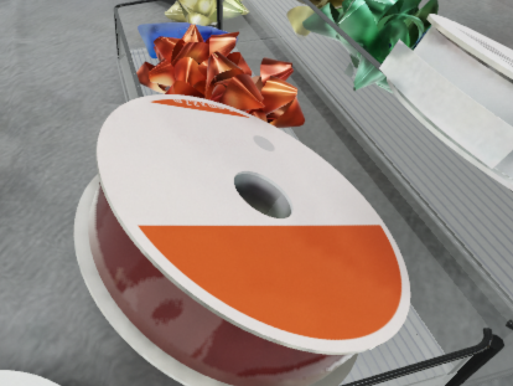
What gripper opening do I need for the ribbon spool seen at (x=179, y=255)?
3.0 inches
Camera-to-ribbon spool seen at (x=179, y=255) range?
3.5 inches
